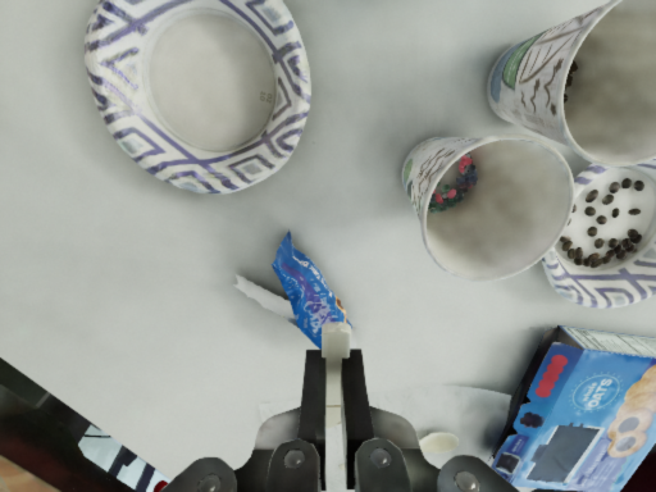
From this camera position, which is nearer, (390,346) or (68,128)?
(68,128)

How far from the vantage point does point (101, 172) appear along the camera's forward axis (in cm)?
30.3

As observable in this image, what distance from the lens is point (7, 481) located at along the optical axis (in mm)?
479

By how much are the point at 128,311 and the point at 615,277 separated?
46.9 cm

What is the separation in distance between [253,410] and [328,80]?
0.35m

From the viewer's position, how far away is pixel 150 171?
27.1 centimetres

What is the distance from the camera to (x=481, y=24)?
0.893 feet

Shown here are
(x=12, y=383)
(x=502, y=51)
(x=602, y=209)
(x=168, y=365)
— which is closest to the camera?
(x=502, y=51)

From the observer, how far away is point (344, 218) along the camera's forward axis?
0.33m

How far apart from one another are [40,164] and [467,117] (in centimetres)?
35.1

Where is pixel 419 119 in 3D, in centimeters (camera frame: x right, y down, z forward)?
(7.5, -10.3, 29.7)

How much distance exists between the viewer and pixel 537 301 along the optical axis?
1.219 ft

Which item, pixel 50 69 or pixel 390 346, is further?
pixel 390 346

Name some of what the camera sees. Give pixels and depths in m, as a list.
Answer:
- paper cup [475, 231]: 0.273 m
- empty patterned paper bowl [233, 95]: 0.282 m
- cream spoon [442, 440]: 0.437 m
- snack wrapper [304, 292]: 0.308 m

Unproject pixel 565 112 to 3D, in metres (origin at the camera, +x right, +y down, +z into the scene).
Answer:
(0.180, -0.102, 0.276)

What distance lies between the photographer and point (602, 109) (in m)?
0.25

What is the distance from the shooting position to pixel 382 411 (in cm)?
10.6

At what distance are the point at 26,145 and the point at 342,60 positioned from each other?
0.855 ft
